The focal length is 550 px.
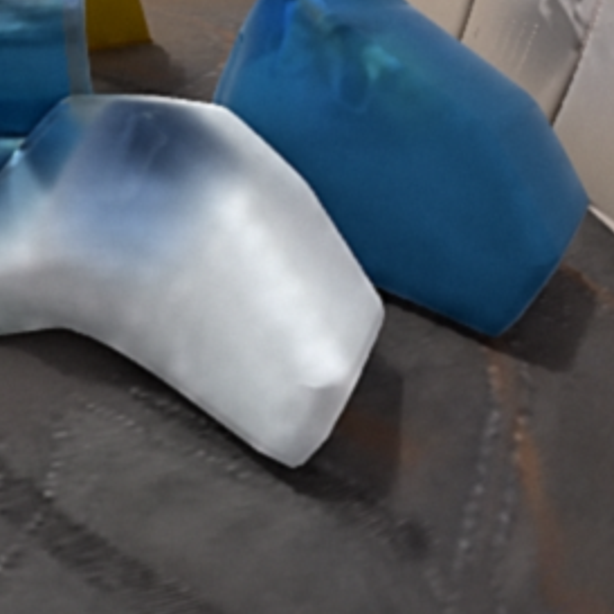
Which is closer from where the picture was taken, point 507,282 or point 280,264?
point 280,264

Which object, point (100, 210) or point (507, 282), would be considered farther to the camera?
point (507, 282)

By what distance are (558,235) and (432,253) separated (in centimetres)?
6.9

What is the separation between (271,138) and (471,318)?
0.479ft

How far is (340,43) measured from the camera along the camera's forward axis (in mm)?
251

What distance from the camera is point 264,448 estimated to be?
0.212 metres

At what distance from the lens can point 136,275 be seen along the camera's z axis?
200 millimetres

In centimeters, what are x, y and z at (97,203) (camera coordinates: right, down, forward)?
(-7.9, -3.9, 19.4)

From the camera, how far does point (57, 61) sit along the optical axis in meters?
0.195

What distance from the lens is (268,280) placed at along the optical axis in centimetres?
18.3

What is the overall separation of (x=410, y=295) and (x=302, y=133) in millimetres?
107

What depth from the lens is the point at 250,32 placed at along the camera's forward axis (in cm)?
28.7

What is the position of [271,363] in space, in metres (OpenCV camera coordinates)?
(-0.012, 0.020, 0.190)

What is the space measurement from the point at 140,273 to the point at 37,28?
112mm

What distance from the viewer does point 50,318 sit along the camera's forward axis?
0.765 ft

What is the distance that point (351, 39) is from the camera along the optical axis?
24.8 centimetres

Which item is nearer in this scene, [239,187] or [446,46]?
[239,187]
